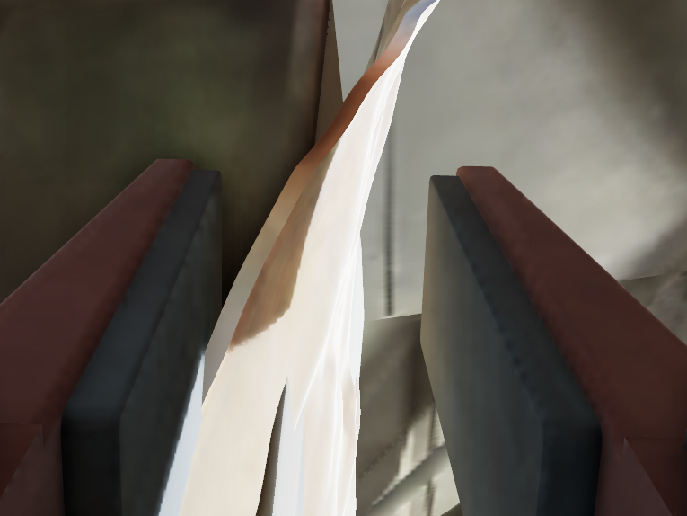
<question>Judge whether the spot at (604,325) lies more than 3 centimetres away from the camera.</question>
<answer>Yes.</answer>
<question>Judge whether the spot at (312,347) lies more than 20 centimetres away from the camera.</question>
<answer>No.</answer>
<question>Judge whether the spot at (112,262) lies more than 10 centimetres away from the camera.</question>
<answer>No.</answer>
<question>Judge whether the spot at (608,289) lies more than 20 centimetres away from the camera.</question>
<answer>No.</answer>
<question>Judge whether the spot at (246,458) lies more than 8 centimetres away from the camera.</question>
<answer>Yes.</answer>
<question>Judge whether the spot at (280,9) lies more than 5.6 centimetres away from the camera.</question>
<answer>Yes.</answer>
